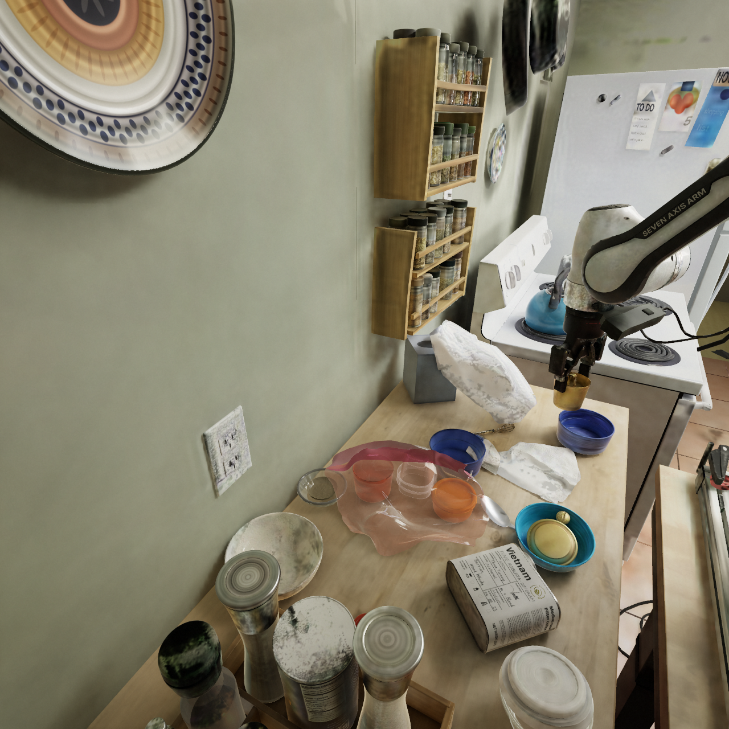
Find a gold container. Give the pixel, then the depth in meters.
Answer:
[569,401], 0.897 meters

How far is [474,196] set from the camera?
4.837 ft

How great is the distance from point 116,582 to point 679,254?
88.2 centimetres

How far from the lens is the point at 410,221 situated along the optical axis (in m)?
0.855

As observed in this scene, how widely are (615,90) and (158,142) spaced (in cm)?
197.7

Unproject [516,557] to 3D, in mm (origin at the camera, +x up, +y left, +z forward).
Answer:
(-276, -217, 630)

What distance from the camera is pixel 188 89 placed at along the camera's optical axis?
1.364ft

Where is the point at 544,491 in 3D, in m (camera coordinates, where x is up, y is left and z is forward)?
(-0.235, -0.335, 0.820)

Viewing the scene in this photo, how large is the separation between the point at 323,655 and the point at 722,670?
0.558m

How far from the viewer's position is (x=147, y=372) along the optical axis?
1.543ft

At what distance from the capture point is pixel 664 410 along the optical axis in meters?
1.220

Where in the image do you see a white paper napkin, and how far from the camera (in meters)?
(553,465), 0.873 meters

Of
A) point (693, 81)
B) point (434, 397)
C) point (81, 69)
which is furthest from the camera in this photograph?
point (693, 81)

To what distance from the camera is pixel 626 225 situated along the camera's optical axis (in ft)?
2.366

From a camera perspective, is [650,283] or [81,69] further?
[650,283]

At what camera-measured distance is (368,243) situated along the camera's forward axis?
0.863 metres

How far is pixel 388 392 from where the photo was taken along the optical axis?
3.774 feet

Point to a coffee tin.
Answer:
(497, 594)

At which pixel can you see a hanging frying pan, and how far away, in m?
[511, 15], 0.941 m

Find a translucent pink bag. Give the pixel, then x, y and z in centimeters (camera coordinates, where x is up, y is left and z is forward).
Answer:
(406, 483), at (-20.0, -7.0, 74.0)

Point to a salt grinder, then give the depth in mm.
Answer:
(385, 644), 392 mm

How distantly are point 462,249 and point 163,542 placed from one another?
2.865 feet

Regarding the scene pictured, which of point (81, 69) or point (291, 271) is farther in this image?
point (291, 271)
